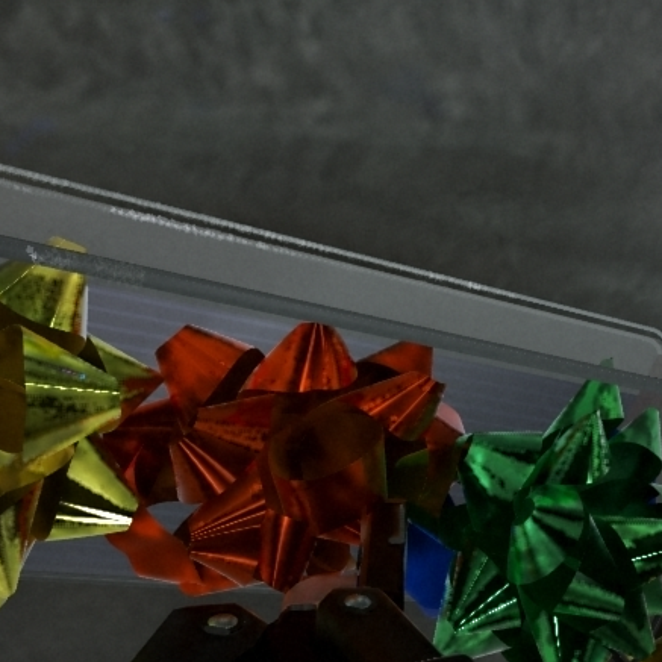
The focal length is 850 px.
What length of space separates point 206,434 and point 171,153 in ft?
0.163

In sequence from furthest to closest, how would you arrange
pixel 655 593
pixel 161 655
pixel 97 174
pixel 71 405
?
pixel 655 593
pixel 97 174
pixel 71 405
pixel 161 655

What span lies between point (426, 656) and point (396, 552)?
0.035 metres

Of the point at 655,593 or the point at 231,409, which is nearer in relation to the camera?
the point at 231,409

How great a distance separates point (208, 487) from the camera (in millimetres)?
143

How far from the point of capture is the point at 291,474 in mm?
170

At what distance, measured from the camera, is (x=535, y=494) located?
14.8cm

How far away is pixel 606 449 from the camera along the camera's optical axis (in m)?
0.159

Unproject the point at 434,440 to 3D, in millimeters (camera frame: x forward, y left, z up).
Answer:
(159, -20, -21)

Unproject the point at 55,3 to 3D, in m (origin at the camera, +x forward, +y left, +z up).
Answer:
(0.144, 0.043, 0.051)

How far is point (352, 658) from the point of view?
0.105 metres

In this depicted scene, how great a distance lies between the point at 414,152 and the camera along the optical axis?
0.537 ft

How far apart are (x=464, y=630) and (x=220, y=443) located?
5.7cm

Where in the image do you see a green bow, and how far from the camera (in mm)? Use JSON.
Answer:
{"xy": [529, 590], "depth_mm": 169}

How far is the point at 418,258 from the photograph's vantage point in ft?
0.585

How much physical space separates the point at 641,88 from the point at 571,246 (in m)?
0.034

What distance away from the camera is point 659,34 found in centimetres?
17.3

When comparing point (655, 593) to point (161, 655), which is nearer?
point (161, 655)
